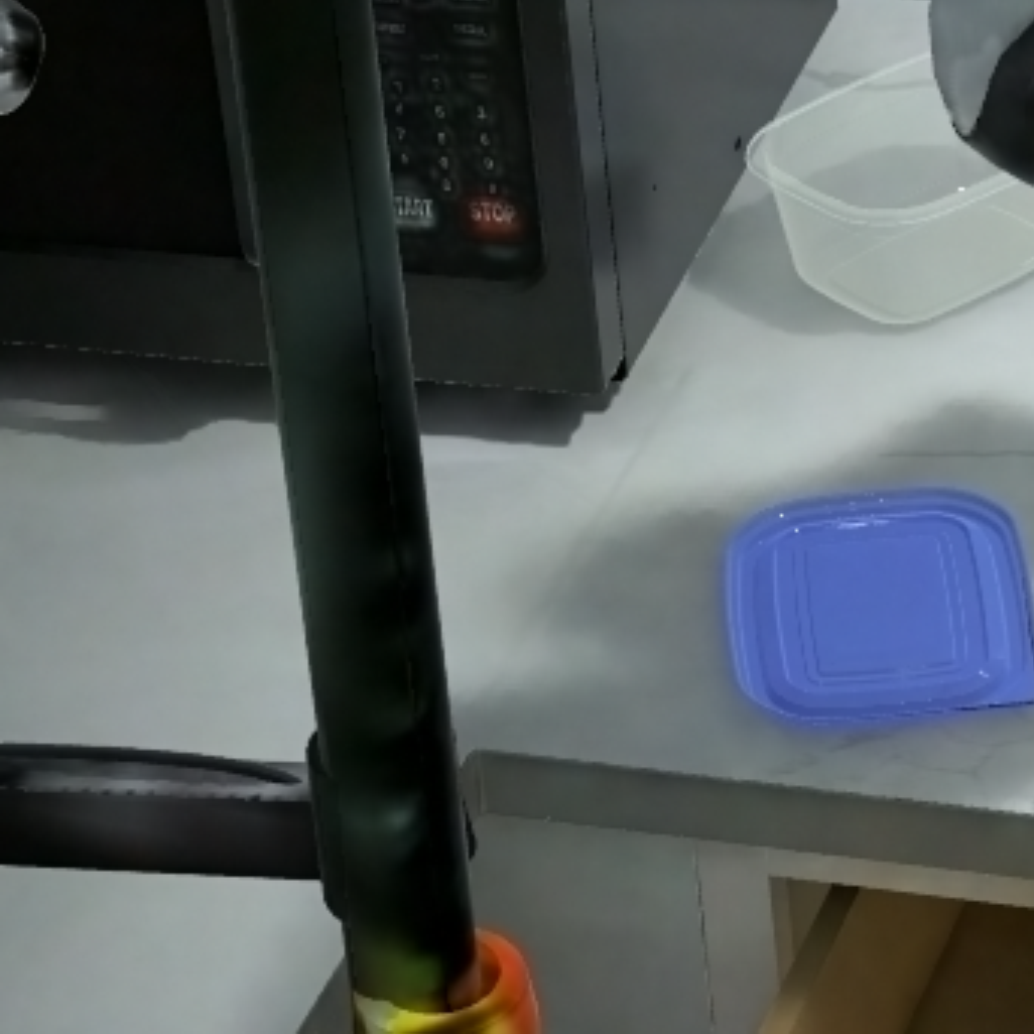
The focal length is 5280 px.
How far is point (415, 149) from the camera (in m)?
2.149
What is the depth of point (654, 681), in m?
2.052
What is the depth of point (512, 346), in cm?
218.3
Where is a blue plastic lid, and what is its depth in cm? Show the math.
Location: (899, 648)
Edge pixels: (726, 628), (1030, 586)
Apparent span = √((1030 − 726)² + (628 − 586)²) = 307 px
True span ≈ 12.1 cm
Distance = focal length × true span ÷ apparent span = 5280 × 12.1 ÷ 307 = 208.1 cm
